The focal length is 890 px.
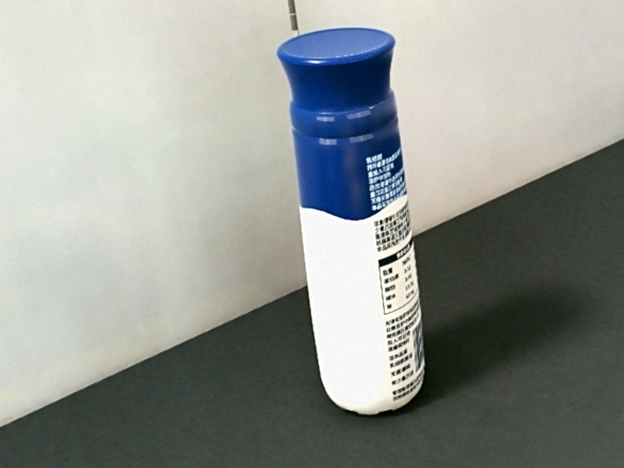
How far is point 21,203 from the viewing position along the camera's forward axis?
0.436 meters

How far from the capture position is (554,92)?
63.0cm

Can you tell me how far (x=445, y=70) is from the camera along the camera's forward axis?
1.847ft

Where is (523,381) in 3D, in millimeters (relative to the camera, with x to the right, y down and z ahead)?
(104, 73, 428)

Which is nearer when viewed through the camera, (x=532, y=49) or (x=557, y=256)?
(x=557, y=256)

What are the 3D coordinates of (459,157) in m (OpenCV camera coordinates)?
(0.100, -0.052, 0.595)

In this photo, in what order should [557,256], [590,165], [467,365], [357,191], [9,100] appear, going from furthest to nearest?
[590,165] > [557,256] > [467,365] > [9,100] > [357,191]

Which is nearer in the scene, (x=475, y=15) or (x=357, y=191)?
(x=357, y=191)

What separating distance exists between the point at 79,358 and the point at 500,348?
221mm

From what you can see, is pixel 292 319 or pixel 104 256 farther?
pixel 292 319

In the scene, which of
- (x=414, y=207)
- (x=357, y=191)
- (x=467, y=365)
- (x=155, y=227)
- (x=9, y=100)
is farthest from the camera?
(x=414, y=207)

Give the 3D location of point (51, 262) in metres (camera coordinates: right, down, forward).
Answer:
(-0.128, 0.014, 0.454)

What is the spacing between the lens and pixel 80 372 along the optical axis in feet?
1.583

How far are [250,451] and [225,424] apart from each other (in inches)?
0.99

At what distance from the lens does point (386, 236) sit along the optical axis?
0.377 meters

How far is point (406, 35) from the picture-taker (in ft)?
1.758

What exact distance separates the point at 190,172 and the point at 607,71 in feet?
1.145

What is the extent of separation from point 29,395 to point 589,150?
0.440 m

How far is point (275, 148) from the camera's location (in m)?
0.508

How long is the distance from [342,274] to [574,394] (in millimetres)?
131

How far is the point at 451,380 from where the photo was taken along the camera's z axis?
43.7 centimetres

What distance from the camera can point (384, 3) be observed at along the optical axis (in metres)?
0.519

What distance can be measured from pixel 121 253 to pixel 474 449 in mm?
209
